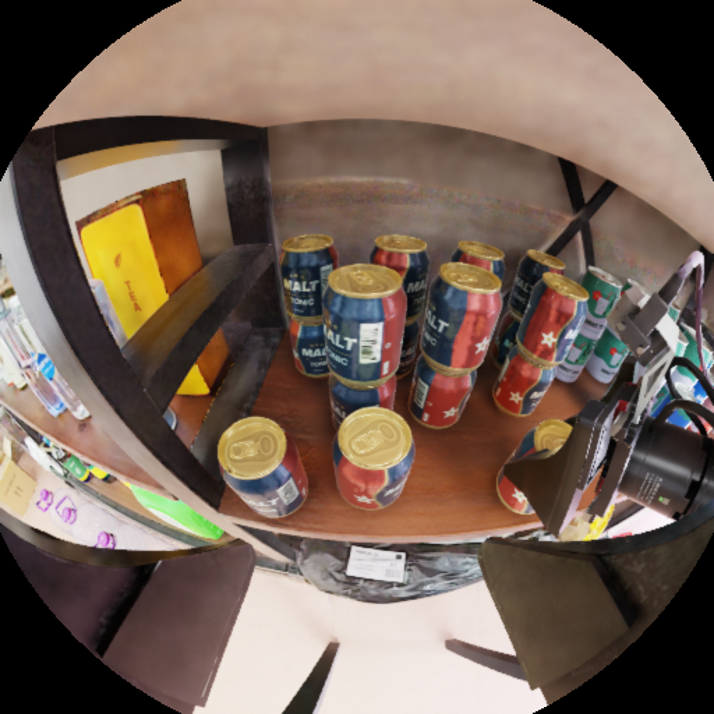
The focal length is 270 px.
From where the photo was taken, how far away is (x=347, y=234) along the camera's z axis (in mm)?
374

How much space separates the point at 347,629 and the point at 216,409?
3.562 feet

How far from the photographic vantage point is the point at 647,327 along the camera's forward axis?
0.272ft

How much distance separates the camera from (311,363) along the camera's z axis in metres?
0.334

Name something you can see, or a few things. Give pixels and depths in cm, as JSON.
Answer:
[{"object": "red blue can", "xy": [374, 453], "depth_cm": 18.5}]

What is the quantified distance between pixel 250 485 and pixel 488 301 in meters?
0.220

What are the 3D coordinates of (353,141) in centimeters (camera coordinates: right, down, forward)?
(-0.5, -28.4, 28.3)

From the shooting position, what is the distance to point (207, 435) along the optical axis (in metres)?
0.284

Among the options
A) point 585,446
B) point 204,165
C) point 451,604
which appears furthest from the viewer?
point 451,604

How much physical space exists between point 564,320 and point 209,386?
41.9 cm

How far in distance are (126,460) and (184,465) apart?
0.584 ft

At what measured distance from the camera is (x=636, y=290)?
0.350ft

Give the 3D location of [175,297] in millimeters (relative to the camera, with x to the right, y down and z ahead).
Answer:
(-187, -61, 234)

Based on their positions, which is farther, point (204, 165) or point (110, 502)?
point (110, 502)

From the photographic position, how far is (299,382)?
35.9 centimetres

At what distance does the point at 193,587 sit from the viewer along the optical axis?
0.137 ft

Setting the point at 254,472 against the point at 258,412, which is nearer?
the point at 254,472

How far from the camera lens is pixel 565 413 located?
1.008ft
